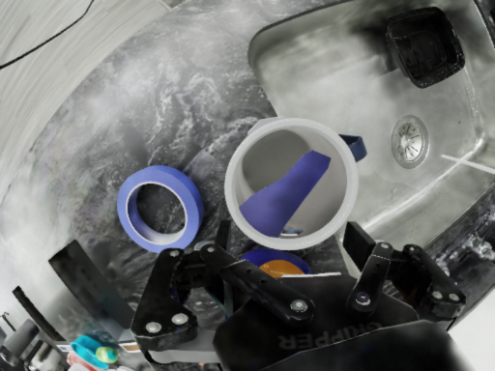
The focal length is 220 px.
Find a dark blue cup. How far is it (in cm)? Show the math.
Location: (299, 182)
Opposite edges: (261, 244), (321, 123)
Apparent size = √((321 - 261)² + (244 - 123)²) = 135 px
Real size ≈ 9.2 cm
Distance from the camera = focal length × real size / apparent size = 220 × 9.2 / 135 = 15.0 cm
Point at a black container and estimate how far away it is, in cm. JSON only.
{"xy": [427, 29], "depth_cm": 28.8}
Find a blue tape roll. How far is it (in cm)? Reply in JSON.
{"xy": [188, 202], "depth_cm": 23.1}
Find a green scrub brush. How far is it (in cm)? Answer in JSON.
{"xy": [102, 354], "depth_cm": 29.6}
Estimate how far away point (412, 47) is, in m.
0.307
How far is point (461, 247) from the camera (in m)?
0.259
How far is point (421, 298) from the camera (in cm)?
8.5
